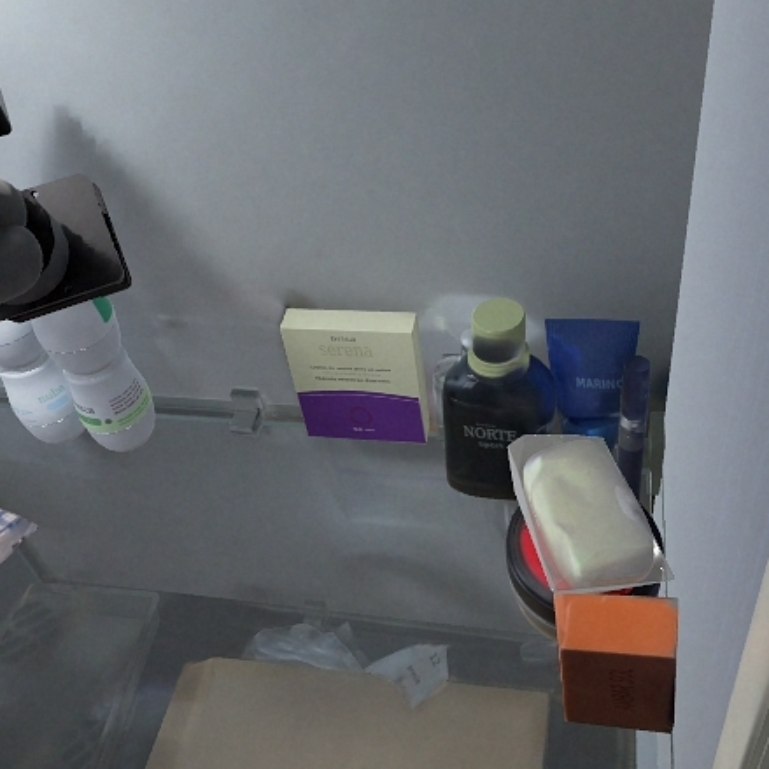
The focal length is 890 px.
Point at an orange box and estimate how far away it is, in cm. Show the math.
Location: (606, 664)
Edge pixels: (560, 661), (675, 665)
Size in pixels = √((675 − 560)² + (665 − 661)²) = 115 px
Real size ≈ 5.5 cm
Depth = focal length × real size / size in pixels = 890 × 5.5 / 115 = 42.6 cm
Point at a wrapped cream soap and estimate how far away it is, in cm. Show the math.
Location: (578, 526)
Edge pixels: (531, 532), (633, 494)
Size in pixels = √((633 − 531)² + (532 − 494)²) = 109 px
Real size ≈ 6.3 cm
Depth = focal length × real size / size in pixels = 890 × 6.3 / 109 = 51.4 cm
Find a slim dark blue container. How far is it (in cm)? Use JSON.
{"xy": [633, 459], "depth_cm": 56.3}
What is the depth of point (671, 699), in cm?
45.6
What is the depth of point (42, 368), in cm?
65.4
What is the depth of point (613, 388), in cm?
55.1
